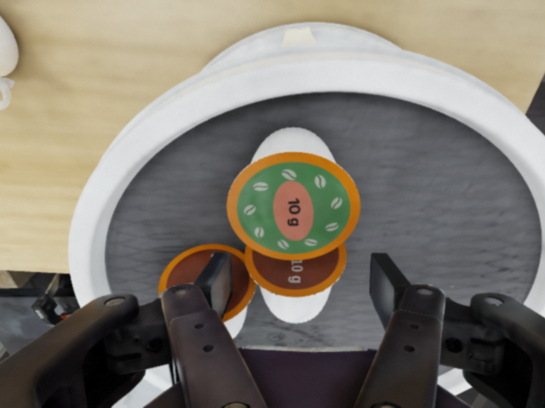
estimated depth of the surface at 186,168: 0.162 m
estimated depth of the upright coffee pod @ 291,184: 0.113 m
estimated depth of the surface at 476,312: 0.091 m
estimated depth of the surface at 492,103: 0.124 m
estimated depth of the surface at 210,15: 0.280 m
estimated depth of the surface at 267,322: 0.228 m
the surface at 210,15 distance from the surface at 492,103: 0.244 m
